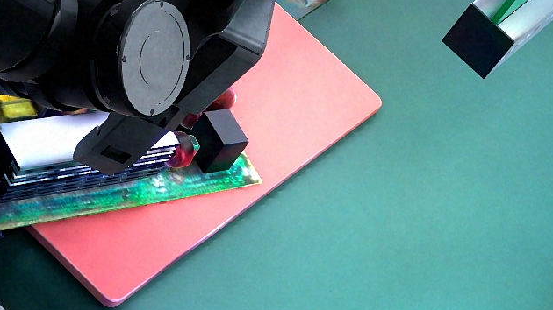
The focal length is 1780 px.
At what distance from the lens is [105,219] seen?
159.2 centimetres

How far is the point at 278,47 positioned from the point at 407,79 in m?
0.173

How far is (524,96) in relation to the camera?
2044mm

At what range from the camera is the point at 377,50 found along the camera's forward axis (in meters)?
1.967

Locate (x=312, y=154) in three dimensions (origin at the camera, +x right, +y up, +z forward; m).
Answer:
(0.036, 0.000, 1.782)

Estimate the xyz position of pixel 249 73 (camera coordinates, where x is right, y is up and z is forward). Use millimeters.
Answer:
(-27, 84, 1816)

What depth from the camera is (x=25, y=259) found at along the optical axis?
1.554m

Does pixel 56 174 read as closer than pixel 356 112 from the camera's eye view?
Yes

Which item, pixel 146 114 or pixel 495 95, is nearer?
pixel 146 114

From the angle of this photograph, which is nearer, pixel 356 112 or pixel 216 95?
pixel 216 95

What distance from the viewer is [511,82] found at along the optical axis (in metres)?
2.049

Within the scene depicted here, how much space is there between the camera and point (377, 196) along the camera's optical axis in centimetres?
180.9

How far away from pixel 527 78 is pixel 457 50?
89.8 cm

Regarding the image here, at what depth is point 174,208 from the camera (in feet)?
5.386

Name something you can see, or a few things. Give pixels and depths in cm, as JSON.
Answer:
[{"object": "pink mat", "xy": [110, 259], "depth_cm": 156.4}]

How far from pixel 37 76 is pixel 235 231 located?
643 millimetres

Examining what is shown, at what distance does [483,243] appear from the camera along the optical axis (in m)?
1.842

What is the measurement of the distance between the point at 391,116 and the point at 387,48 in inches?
4.24
